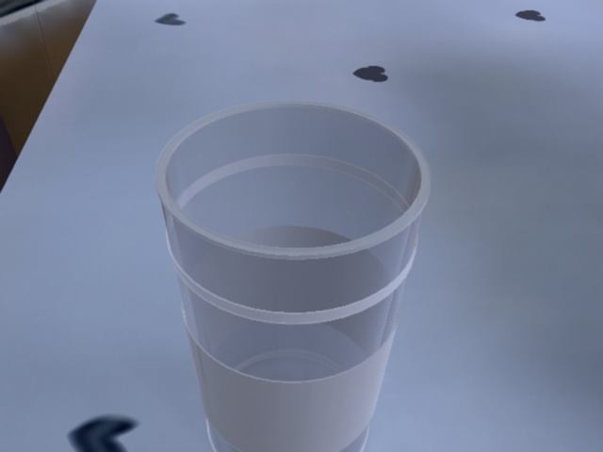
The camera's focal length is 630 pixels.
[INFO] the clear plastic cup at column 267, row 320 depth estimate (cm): 16
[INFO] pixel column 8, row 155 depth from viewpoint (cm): 73
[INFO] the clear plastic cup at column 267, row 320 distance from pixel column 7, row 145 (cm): 67
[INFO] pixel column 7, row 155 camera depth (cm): 72
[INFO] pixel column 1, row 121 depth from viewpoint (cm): 72
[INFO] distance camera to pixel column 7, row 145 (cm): 73
